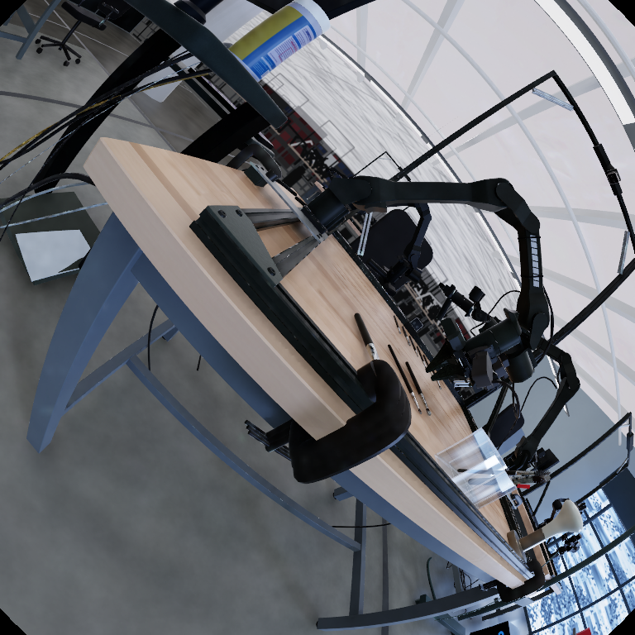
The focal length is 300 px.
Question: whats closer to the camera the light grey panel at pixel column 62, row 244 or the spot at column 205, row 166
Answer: the spot at column 205, row 166

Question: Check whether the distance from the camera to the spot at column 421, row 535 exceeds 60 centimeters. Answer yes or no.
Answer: no

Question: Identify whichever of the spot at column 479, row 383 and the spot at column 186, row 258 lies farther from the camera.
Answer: the spot at column 479, row 383

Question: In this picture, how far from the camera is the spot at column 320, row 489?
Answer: 125.2 centimeters

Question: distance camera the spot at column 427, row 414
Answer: 46.2 centimeters

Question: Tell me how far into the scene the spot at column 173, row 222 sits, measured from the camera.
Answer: 18.8 centimeters

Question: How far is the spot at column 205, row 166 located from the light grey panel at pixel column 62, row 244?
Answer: 88.0 centimeters

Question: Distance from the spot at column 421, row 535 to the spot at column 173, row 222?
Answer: 48.9 centimeters

